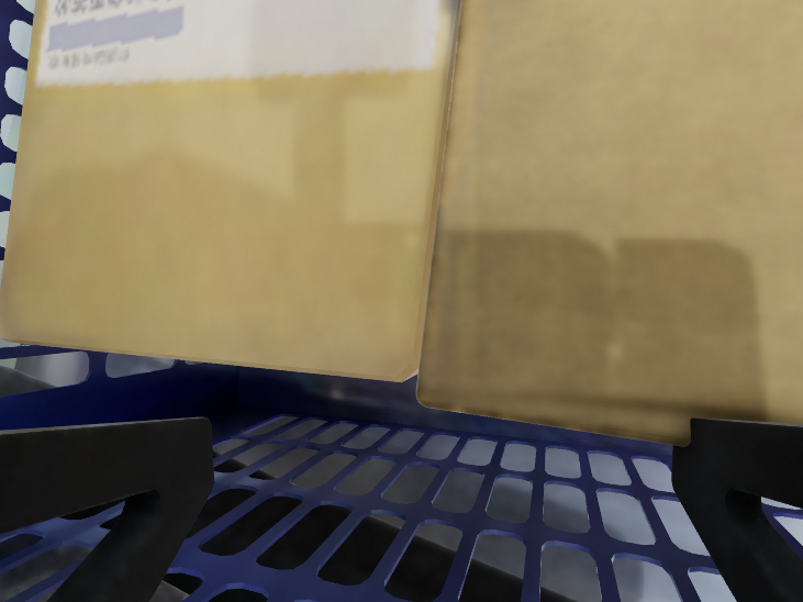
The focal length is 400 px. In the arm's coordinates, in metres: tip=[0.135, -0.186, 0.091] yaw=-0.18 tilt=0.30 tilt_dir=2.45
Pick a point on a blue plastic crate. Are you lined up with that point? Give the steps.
Blue plastic crate: pixel (246, 401)
Spot straight below the gripper: (518, 347)
Offset right in the picture ≈ -0.185 m
Offset up in the picture ≈ -0.040 m
Picture right, in the arm's axes = (cos(yaw), sin(yaw)) = (cos(-0.18), sin(-0.18)) = (0.984, -0.179)
Picture up, in the arm's axes = (-sin(yaw), cos(yaw)) = (0.179, 0.984)
Move = offset right × picture right + offset up × picture up = -0.185 × (0.984, -0.179) + (-0.040) × (0.179, 0.984) = (-0.189, -0.006) m
New position = tip + move = (0.135, -0.186) + (-0.189, -0.006) = (-0.054, -0.192) m
Length of the move = √((-0.189)² + (-0.006)²) = 0.189 m
Lined up (within 0.02 m)? 0.189 ≥ 0.02, so no
